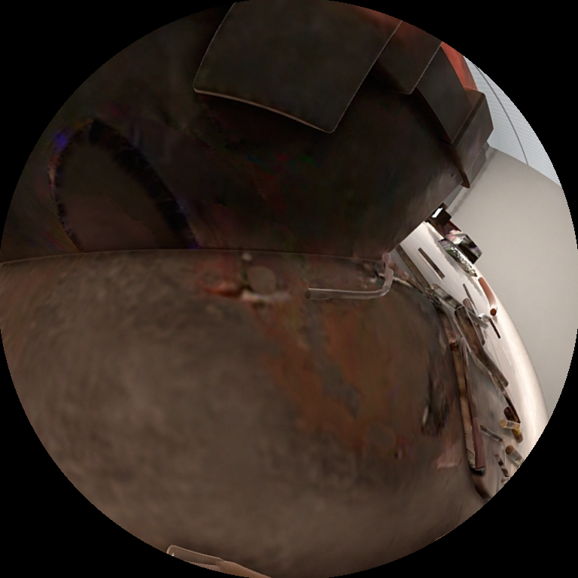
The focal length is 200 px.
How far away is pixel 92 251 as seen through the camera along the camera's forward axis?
0.066 meters

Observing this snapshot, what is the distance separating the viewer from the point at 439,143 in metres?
0.073

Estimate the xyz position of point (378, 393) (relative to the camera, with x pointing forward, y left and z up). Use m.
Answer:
(0.086, -0.046, -0.054)

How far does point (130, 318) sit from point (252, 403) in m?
0.058

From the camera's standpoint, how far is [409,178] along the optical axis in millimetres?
96

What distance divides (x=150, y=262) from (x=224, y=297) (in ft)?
0.142

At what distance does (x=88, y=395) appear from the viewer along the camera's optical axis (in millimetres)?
36

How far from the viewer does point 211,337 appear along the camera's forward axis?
0.243 ft

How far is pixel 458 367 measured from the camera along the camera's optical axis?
12.4 centimetres

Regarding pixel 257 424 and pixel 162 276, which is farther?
pixel 162 276

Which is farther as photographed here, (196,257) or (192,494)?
(196,257)

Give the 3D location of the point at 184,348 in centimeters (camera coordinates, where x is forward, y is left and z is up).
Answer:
(6.6, 3.9, -2.2)

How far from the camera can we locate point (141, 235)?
2.93 inches

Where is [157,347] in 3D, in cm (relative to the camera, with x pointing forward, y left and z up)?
(6.1, 4.9, -2.2)

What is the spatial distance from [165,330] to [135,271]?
0.036m

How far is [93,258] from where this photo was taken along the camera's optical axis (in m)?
0.067

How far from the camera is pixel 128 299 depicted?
66 mm

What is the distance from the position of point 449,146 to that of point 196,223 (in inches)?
5.74

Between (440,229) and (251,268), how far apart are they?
106.2 cm

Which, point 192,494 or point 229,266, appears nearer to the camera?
point 192,494

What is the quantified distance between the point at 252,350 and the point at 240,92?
0.087 metres
